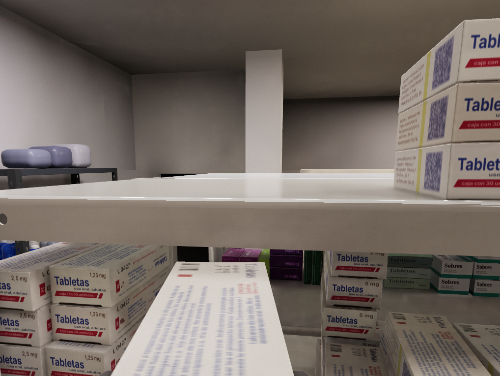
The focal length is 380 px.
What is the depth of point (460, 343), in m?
0.25
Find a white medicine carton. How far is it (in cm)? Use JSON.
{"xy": [135, 263], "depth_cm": 27.7}
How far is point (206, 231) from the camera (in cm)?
19.5
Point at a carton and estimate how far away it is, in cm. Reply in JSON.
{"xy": [456, 173], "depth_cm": 17.5}
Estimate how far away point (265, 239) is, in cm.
19.1
